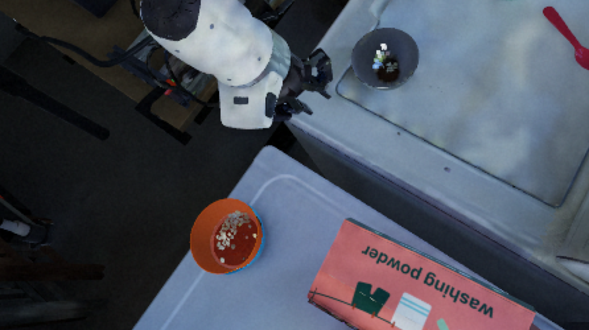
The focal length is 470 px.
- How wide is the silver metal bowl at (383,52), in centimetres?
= 12.1
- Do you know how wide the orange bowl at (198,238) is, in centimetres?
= 11.5
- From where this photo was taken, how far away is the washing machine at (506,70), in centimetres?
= 85.0
